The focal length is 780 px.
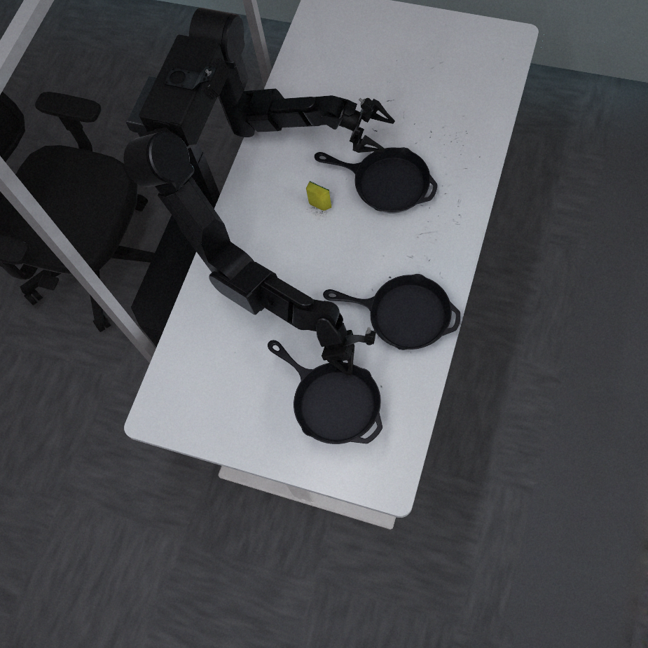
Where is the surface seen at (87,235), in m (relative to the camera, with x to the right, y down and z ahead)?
(-0.841, -0.314, 2.780)

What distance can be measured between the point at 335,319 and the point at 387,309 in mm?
284

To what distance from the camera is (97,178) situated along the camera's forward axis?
2853 millimetres

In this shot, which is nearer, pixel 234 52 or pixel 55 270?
pixel 234 52

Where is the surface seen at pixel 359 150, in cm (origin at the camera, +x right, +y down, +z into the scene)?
(10.2, -49.4, 220.9)

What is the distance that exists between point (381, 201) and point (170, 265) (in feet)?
3.27

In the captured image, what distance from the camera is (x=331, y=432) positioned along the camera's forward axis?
77.14 inches

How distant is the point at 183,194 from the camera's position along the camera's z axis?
1901 millimetres

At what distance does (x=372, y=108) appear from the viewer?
2.13m

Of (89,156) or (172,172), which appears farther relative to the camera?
(89,156)

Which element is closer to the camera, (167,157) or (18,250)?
(167,157)

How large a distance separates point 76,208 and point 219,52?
3.624 ft

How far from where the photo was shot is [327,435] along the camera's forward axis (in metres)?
1.96

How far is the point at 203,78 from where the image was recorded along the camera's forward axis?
1841mm

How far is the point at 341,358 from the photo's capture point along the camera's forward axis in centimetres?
194.6

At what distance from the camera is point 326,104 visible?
85.79 inches

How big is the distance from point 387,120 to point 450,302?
570mm

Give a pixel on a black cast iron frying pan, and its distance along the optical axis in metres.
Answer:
[324, 416], 1.980 metres

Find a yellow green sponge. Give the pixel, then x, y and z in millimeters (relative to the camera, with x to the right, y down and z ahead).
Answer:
[318, 193], at (-16, -374, 2229)
